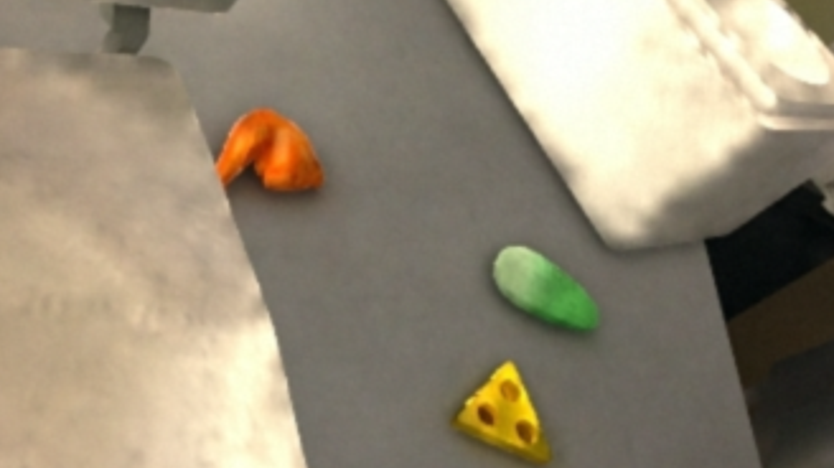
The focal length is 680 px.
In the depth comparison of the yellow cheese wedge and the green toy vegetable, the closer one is the yellow cheese wedge.
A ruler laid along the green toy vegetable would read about 71 mm.
